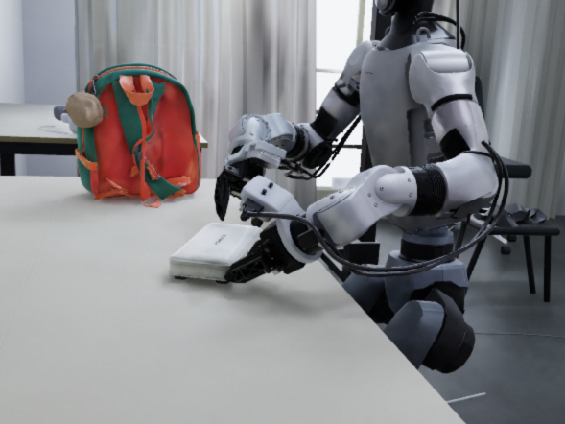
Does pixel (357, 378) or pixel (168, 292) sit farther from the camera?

Looks like pixel (168, 292).

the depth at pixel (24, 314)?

Somewhere near 0.828 metres.

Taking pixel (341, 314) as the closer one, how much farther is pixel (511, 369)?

Something like 1.731 metres.

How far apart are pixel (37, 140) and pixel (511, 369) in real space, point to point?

Straight line: 1.752 metres.

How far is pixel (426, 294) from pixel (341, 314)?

Roughly 0.367 metres.

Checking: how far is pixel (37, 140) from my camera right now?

2.348 metres from the camera.

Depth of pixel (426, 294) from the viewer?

Depth: 1.209 metres.

